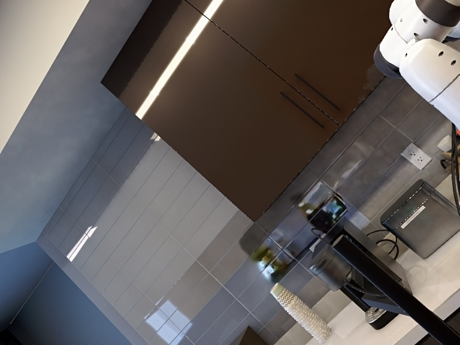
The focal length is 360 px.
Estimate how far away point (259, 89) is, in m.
1.532
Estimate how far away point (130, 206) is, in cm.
215.9
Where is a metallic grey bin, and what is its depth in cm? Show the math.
Location: (425, 208)
Endpoints: (403, 243), (443, 195)
Size in pixels = √((443 - 403)² + (243 - 195)²) = 62 px
Physical size ≈ 24.4 cm
Depth = focal length · physical size / size in pixels = 360 · 24.4 / 62 = 141.7 cm
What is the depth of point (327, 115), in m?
1.460
